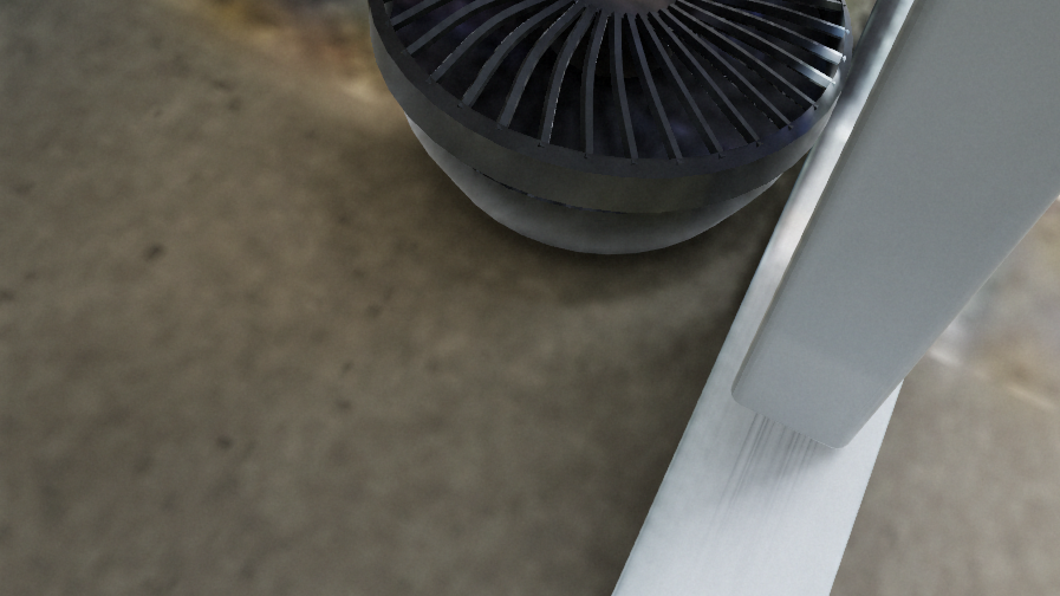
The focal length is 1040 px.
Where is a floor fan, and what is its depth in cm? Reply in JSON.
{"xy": [677, 49], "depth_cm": 41.0}
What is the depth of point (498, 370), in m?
0.445
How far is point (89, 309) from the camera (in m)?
0.442
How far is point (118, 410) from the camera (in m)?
0.423
